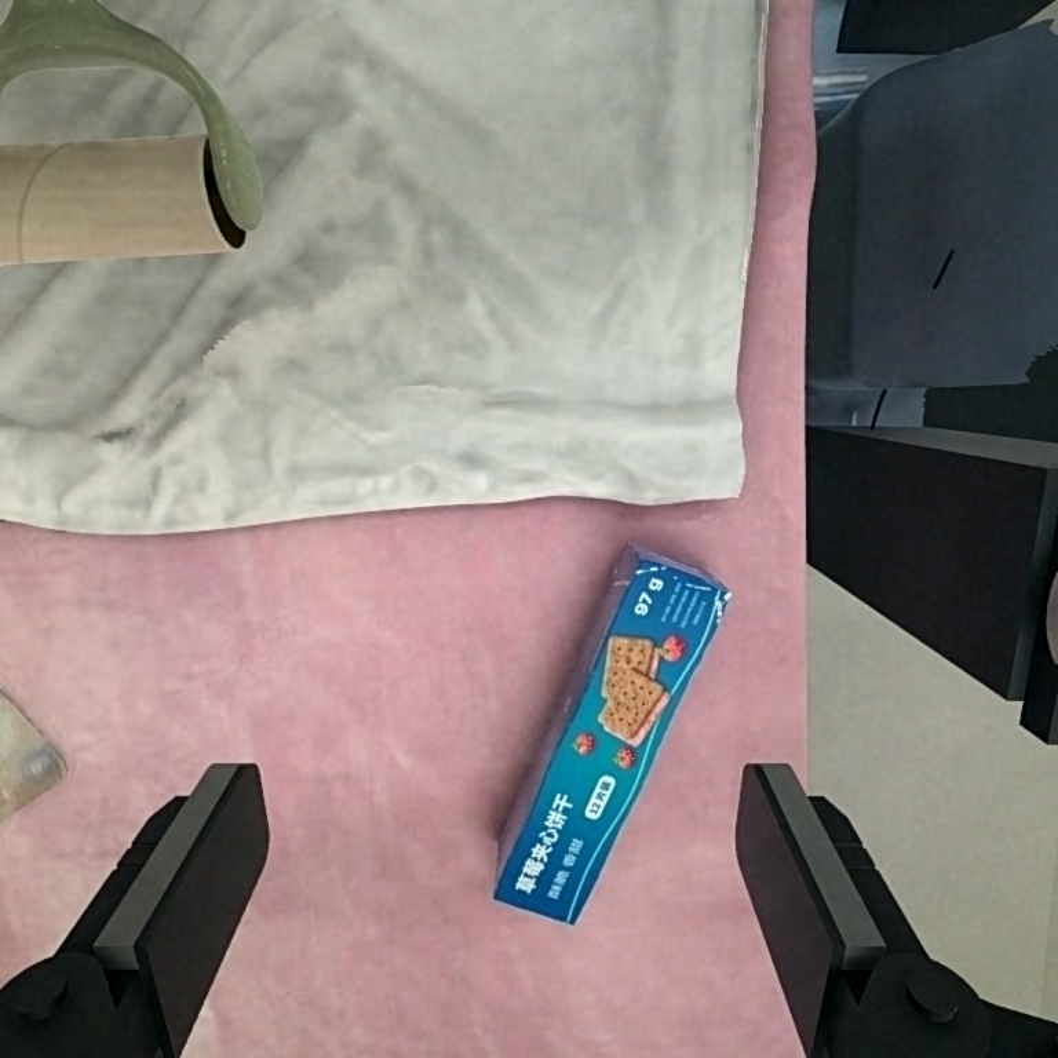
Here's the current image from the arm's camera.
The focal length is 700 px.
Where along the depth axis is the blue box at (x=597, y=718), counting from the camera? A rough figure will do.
~37 cm
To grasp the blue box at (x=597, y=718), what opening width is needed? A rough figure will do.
~7 cm
